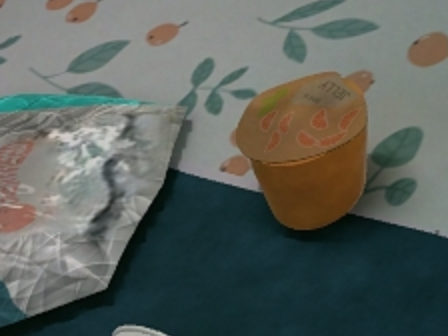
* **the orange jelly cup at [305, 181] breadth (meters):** 0.08
